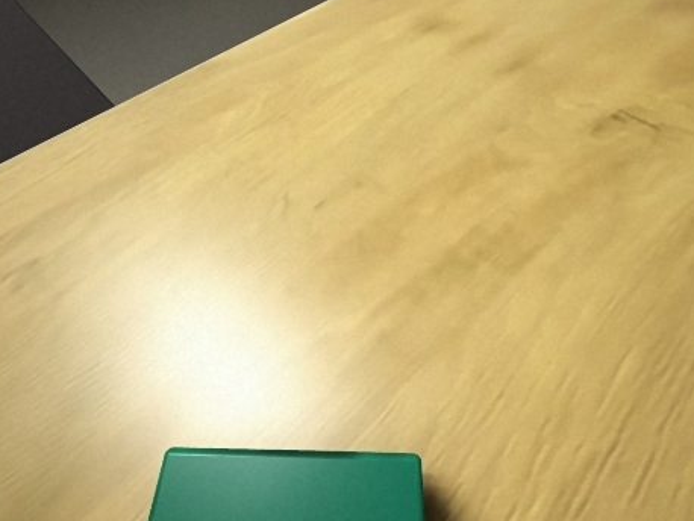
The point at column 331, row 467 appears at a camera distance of 0.068 m.
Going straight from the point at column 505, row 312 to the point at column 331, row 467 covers 0.094 m.
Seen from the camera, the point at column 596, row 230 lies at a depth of 0.152 m.
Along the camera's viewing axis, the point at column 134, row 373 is 0.129 m out.
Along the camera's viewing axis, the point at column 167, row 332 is 0.137 m out.
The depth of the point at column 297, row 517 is 0.064 m.
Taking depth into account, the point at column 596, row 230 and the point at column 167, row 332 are 0.177 m apart.
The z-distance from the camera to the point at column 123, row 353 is 0.133 m.
